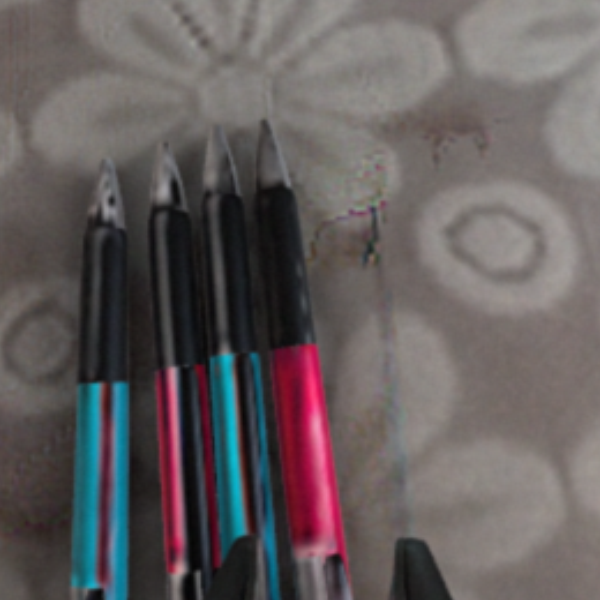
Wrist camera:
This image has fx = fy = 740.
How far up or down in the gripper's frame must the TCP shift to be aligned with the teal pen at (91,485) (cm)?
down 2.2 cm
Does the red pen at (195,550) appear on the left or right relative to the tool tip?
left
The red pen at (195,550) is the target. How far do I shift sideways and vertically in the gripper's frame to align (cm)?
left 2.5 cm; down 2.9 cm
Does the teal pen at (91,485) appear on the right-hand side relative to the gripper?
no
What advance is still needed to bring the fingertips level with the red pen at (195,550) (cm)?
2.6 cm
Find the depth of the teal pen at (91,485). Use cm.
14.3 cm
